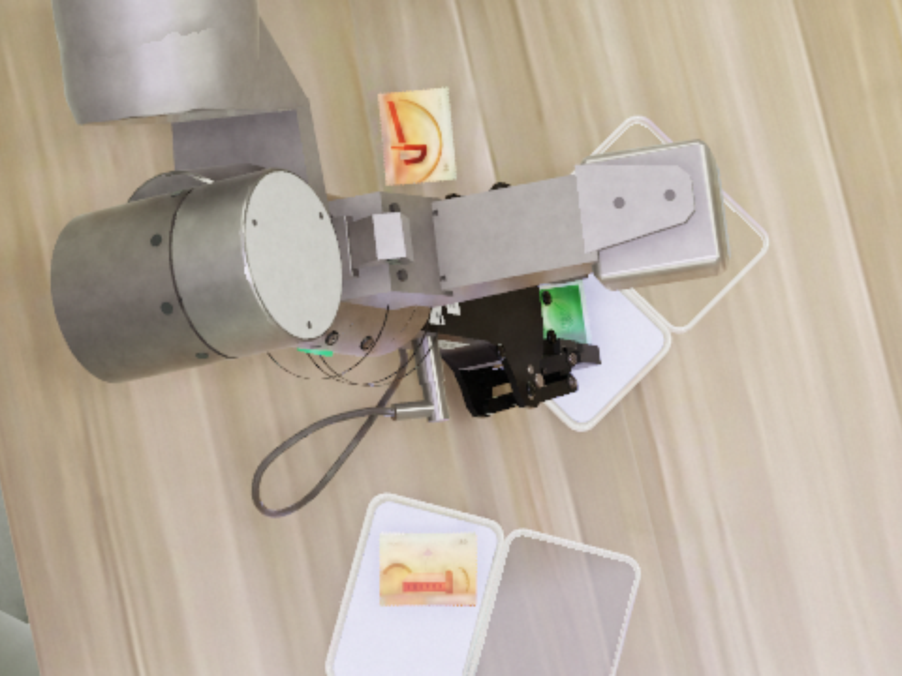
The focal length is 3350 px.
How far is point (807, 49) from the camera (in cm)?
141.8
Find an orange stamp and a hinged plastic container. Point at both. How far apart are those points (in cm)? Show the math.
Orange stamp: pixel (412, 143), depth ≈ 141.5 cm
Hinged plastic container: pixel (545, 605), depth ≈ 138.0 cm
Difference in the image plane ≈ 20.1 cm
Depth difference = 141.5 − 138.0 = 3.5 cm
Straight-line distance = √(difference in the image plane² + depth difference²) = √(20.1² + 3.5²) = 20.4 cm
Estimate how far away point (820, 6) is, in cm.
142.1
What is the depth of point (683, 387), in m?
1.396
